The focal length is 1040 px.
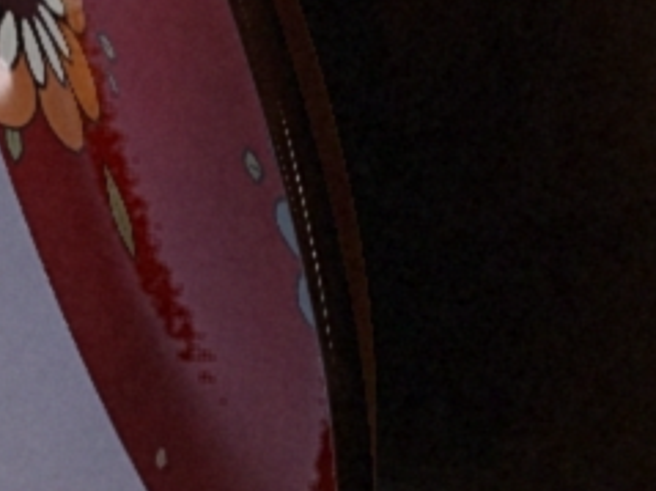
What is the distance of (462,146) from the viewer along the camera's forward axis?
0.324 ft

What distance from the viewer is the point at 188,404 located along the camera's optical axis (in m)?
0.195

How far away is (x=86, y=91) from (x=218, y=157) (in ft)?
0.211

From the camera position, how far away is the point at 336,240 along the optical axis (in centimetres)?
8.7

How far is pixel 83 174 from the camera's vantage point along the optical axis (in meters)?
0.212

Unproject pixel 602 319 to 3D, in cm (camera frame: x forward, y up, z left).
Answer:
(8.8, -0.6, -2.3)

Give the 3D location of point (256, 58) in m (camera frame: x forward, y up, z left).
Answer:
(0.083, 0.015, 0.006)

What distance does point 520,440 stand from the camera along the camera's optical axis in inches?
4.18

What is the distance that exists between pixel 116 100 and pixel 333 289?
0.100 meters

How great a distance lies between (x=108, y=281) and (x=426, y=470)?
4.17 inches

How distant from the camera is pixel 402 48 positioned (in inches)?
4.05

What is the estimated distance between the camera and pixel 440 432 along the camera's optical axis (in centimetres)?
12.3

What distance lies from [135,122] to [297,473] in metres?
0.063

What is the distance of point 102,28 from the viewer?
0.169m

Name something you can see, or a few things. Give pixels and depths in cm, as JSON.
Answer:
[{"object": "red plate", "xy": [86, 42], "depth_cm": 18.1}]
